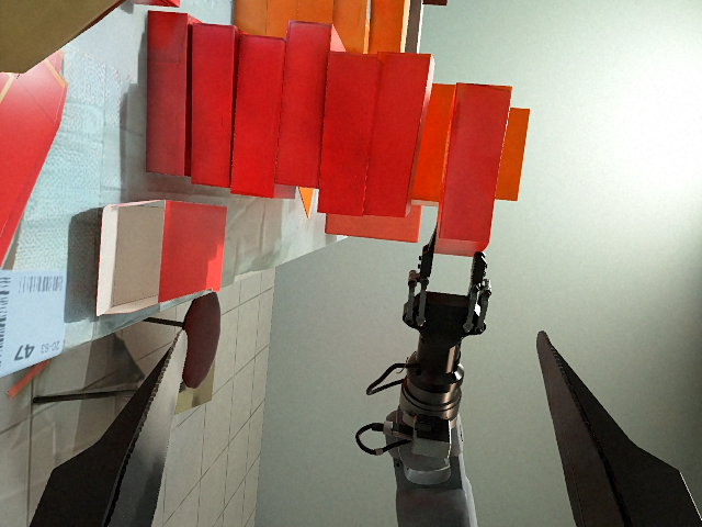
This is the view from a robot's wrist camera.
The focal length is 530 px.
est. distance the point at <154, 87> to the red paper carton at <131, 257> (cm): 16.9
est. distance the red box at <475, 192> to the point at <227, 47> (cm): 27.3
est. distance the point at <160, 289> to the point at <378, 141> (cm): 25.0
est. distance the point at <67, 467> to the point at <212, 249> (cm): 54.1
the red box at <475, 192> distance to camera (cm): 49.7
